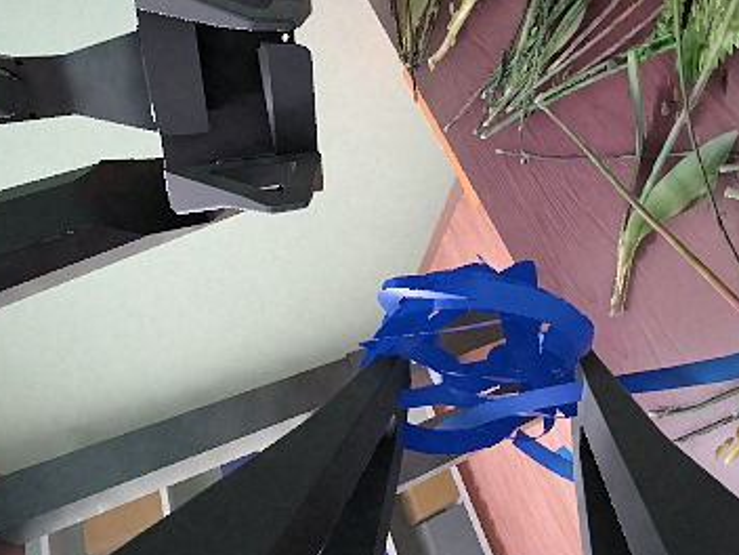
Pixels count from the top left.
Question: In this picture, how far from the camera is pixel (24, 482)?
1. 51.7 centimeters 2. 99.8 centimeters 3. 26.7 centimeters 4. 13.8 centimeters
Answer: 1

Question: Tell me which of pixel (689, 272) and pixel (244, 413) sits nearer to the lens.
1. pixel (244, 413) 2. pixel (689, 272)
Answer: 2

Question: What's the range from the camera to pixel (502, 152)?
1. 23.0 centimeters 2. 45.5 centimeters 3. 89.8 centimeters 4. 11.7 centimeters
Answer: 2

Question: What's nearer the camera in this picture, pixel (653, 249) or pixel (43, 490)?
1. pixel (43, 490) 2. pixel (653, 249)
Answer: 2

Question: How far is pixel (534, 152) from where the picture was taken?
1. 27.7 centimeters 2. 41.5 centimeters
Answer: 2

